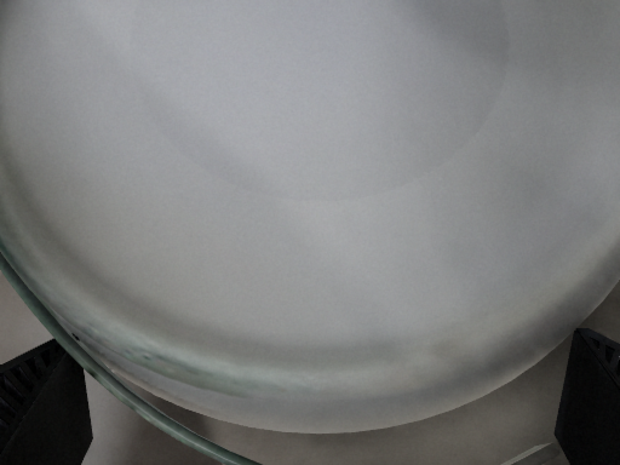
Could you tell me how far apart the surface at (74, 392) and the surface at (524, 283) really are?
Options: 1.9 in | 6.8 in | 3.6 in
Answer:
3.6 in
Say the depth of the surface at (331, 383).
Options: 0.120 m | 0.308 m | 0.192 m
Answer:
0.120 m
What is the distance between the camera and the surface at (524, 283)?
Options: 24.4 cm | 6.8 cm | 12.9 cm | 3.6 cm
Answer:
12.9 cm
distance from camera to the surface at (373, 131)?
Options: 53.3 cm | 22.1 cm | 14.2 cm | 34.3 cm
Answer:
14.2 cm
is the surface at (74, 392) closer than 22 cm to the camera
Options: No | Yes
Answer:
Yes
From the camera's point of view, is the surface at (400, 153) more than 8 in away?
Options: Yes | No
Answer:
No
